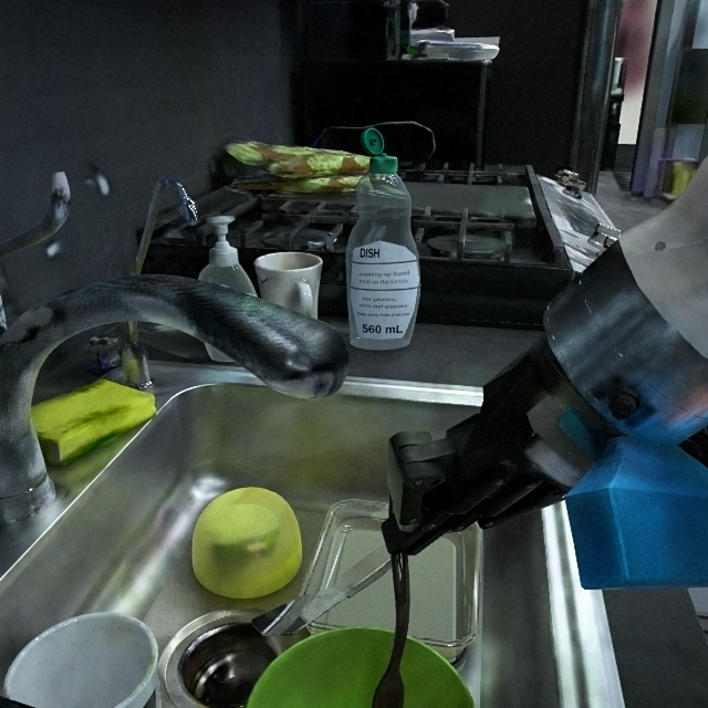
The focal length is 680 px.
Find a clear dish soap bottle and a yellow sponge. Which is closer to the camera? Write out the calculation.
Clear dish soap bottle: pixel (373, 239), depth ~ 76.3 cm
Yellow sponge: pixel (103, 415), depth ~ 61.1 cm
Depths: 61.1 < 76.3
Closer: yellow sponge
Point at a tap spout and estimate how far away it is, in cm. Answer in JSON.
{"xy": [256, 330], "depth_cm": 35.9}
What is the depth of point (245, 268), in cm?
92.3
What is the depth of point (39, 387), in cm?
72.8
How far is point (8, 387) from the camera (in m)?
0.467
